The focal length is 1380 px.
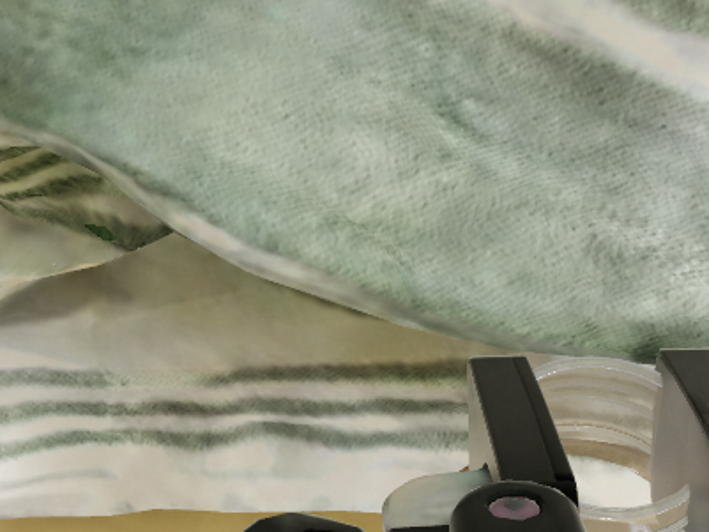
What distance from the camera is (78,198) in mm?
291

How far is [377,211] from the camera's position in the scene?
0.258m

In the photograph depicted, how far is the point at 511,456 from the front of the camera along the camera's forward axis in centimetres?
14.0

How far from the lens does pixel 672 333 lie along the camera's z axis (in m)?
0.264

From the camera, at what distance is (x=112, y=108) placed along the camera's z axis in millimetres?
246

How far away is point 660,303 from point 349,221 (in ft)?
0.204

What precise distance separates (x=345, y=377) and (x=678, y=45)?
0.404ft

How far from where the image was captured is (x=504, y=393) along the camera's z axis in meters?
0.155

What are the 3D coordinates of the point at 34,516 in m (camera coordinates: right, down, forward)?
(-0.092, 0.072, 0.390)

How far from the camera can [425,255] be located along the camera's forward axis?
10.20 inches

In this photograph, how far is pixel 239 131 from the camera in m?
0.252

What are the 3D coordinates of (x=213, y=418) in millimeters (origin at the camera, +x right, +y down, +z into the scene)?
(-36, 39, 352)

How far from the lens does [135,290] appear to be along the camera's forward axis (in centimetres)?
33.0

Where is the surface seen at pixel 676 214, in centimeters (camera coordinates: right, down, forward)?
(6.3, -1.0, 27.4)
